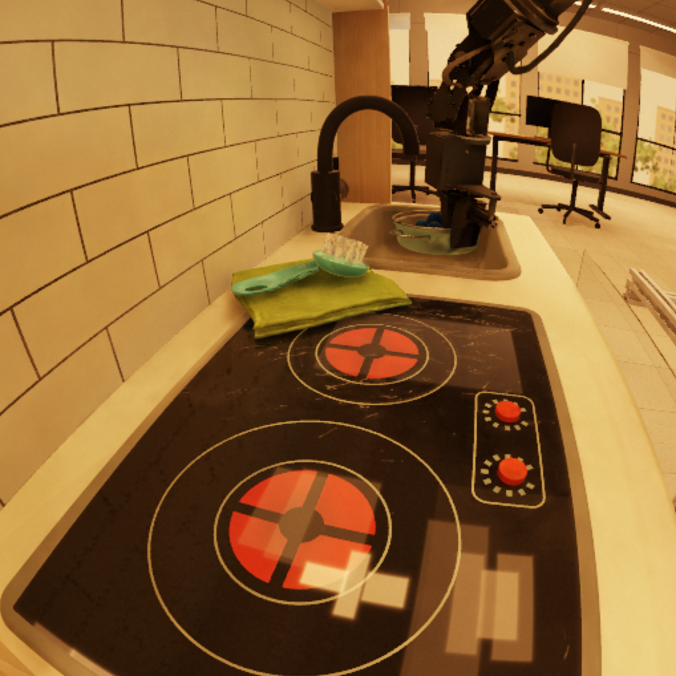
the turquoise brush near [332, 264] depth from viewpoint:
277 mm
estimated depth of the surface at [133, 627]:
91 mm
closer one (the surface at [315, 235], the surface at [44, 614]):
the surface at [44, 614]
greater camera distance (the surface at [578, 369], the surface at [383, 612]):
the surface at [578, 369]
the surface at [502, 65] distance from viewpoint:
264 mm
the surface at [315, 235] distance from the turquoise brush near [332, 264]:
167 mm
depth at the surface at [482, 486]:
140 mm
